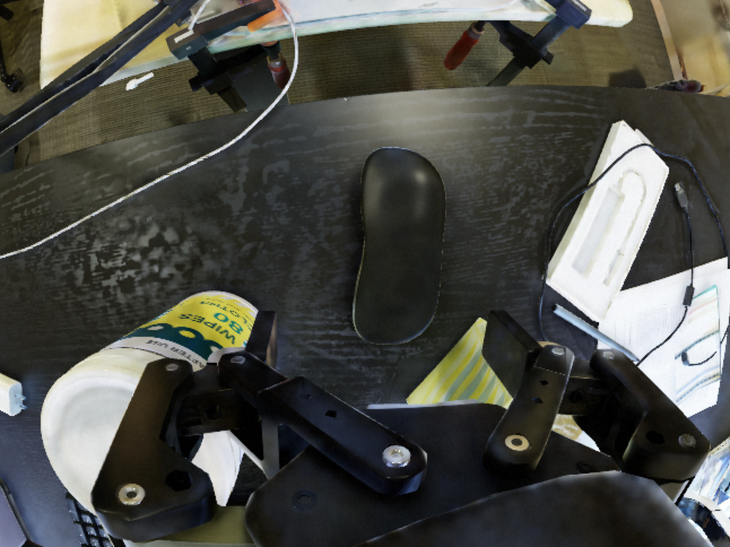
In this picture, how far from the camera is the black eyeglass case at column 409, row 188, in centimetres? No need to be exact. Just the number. 32
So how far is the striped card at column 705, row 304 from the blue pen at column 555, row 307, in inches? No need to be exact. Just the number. 11
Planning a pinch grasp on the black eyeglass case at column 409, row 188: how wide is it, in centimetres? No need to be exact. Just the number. 7
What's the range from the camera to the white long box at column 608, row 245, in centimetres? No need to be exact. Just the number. 35
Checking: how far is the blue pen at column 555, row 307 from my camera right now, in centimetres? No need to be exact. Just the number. 36
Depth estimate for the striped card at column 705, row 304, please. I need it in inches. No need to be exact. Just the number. 14
